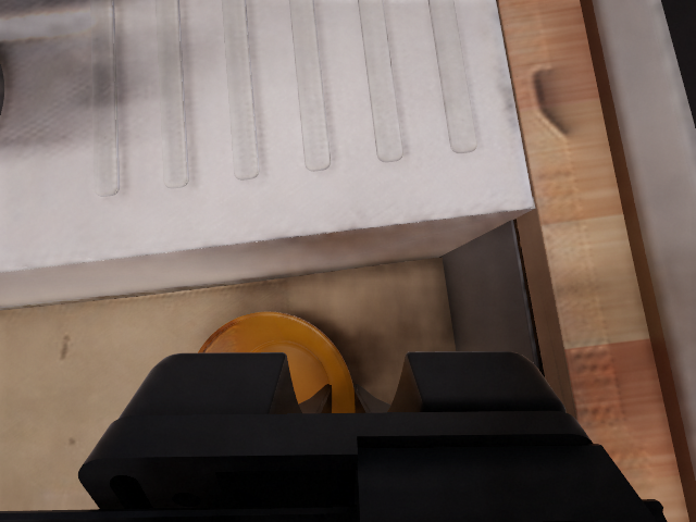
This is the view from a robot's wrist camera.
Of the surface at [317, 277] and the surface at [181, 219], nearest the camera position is the surface at [181, 219].
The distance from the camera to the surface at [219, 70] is 8.5 cm.
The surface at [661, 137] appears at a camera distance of 6.8 cm.
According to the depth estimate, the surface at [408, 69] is 8.2 cm from the camera.
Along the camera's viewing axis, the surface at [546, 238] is 7.6 cm out.
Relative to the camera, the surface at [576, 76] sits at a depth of 8.0 cm.
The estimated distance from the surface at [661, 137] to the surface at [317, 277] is 13.8 cm.
